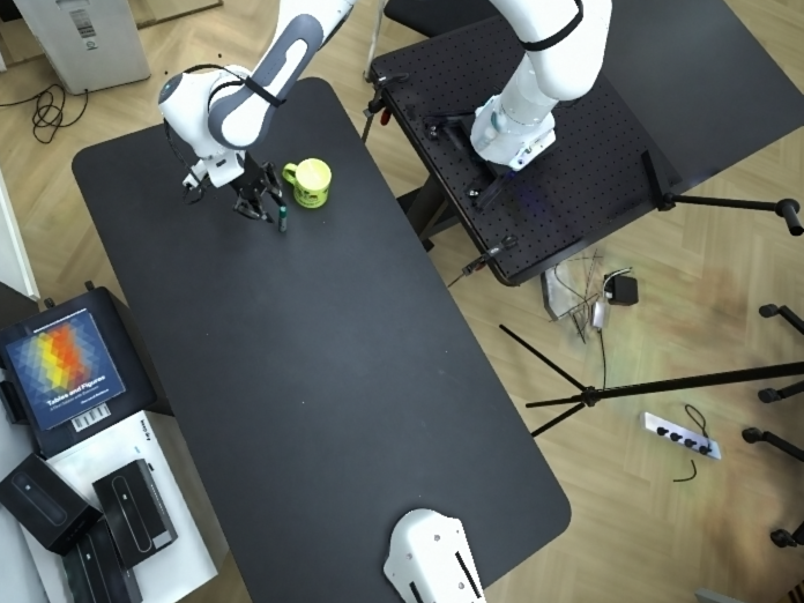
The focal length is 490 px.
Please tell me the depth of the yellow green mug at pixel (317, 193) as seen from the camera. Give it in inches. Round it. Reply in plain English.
The picture puts the yellow green mug at pixel (317, 193) at a depth of 46 inches.

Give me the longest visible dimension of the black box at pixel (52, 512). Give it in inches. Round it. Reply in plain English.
The span of the black box at pixel (52, 512) along its longest direction is 8 inches.

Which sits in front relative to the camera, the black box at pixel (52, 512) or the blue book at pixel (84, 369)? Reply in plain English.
The nearer to the camera, of the black box at pixel (52, 512) and the blue book at pixel (84, 369), is the black box.

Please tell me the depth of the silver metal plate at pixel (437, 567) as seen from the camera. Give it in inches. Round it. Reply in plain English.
The depth of the silver metal plate at pixel (437, 567) is 40 inches.

